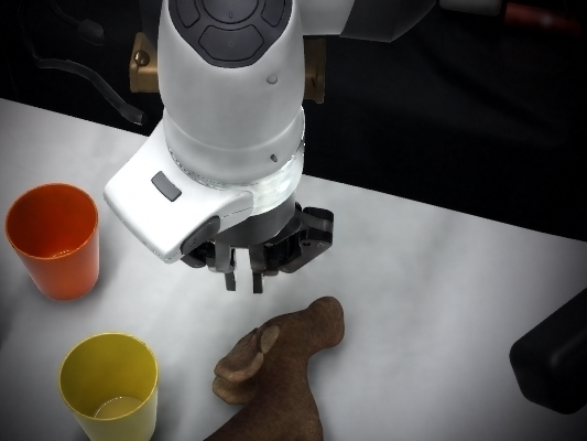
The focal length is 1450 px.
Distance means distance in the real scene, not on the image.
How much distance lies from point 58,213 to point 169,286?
4.46 inches

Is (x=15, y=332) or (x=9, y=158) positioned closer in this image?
(x=15, y=332)

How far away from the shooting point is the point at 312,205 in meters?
1.298

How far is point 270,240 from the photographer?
1017 mm

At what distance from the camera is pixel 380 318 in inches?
48.35

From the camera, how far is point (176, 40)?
2.588 ft

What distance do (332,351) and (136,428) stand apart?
18.7cm

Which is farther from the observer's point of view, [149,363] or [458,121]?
[458,121]

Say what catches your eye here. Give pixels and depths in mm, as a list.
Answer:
- brown plush animal (261, 375): 1151 mm
- orange cup (37, 222): 1238 mm
- yellow cup (101, 386): 1172 mm

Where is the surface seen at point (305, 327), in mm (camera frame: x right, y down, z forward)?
(10, 87, 1169)

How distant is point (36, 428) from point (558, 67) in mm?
564

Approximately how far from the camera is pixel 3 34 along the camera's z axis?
138.5 centimetres

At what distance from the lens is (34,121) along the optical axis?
136.4 cm

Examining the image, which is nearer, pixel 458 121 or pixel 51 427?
pixel 51 427

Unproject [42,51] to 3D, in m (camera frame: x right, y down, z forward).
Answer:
(-0.241, -0.162, 1.388)

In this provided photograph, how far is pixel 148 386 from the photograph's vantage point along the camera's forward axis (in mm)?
1159

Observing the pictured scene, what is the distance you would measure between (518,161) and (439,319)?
0.604 feet

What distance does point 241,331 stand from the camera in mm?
1225
